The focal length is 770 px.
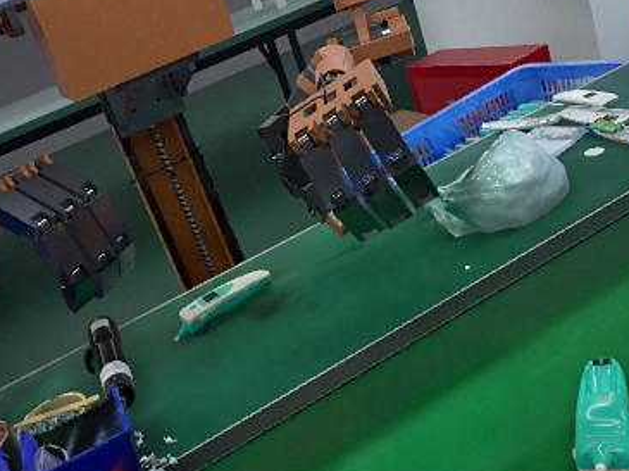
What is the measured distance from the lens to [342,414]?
73.3 cm

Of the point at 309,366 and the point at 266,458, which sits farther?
the point at 309,366

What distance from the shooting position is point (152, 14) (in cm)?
123.1

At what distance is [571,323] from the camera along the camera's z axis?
2.454 ft

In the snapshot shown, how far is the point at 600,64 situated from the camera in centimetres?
166.1

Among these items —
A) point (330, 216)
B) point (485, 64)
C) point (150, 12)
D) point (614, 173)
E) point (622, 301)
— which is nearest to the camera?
point (622, 301)

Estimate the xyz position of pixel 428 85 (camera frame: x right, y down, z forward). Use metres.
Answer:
(0.392, -0.518, 2.650)

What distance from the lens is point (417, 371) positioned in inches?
29.78

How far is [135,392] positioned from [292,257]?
322mm

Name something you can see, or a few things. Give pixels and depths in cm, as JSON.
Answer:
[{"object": "translucent plastic bag", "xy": [510, 199], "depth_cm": 93.6}, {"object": "teal thermometer", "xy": [595, 430], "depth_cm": 58.1}]

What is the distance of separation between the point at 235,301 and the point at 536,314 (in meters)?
0.385

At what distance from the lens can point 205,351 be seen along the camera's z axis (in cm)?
92.5

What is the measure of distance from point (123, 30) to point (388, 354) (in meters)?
0.728

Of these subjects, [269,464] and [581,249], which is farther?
[581,249]

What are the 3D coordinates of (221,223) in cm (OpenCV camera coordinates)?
(-19.9, -2.6, 162.9)

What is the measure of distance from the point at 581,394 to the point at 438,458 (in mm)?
126

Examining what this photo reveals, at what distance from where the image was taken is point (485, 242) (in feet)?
3.104

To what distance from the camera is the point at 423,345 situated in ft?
2.604
